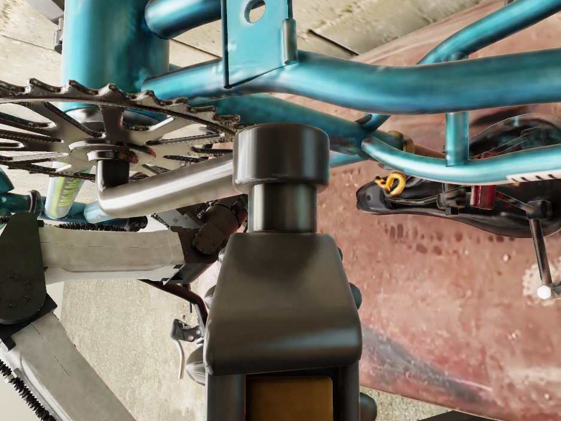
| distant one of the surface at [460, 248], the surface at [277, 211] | the surface at [460, 248] |
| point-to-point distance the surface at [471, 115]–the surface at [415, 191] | 12.0 centimeters |
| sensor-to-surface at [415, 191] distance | 62.4 centimeters |
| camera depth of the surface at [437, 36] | 67.1 centimeters |
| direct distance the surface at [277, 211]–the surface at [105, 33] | 18.0 centimeters |
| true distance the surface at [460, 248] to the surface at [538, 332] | 13.3 centimeters |
